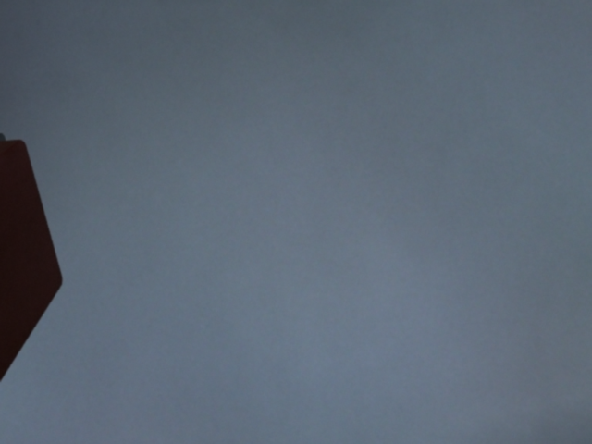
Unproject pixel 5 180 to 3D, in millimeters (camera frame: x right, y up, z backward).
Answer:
(-34, 5, -71)

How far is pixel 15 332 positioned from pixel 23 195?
0.02 meters

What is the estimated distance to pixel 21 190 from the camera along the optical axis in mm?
75

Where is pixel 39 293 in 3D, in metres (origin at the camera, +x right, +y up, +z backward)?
(-0.033, -0.009, -0.078)

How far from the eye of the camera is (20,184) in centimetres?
7.4

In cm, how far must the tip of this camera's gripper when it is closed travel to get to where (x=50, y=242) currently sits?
4.2

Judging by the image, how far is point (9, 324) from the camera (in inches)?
2.74

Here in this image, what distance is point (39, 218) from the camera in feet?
0.26

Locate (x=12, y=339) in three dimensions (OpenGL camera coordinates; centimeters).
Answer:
(-3.2, -1.4, -7.0)

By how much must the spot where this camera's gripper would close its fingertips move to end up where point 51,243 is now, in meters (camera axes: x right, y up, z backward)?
(-0.042, -0.007, -0.002)

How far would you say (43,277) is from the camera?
0.08m

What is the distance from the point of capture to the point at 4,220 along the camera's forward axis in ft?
0.23

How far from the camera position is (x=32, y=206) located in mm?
77

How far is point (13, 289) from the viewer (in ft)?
0.23

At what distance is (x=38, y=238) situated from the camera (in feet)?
0.26
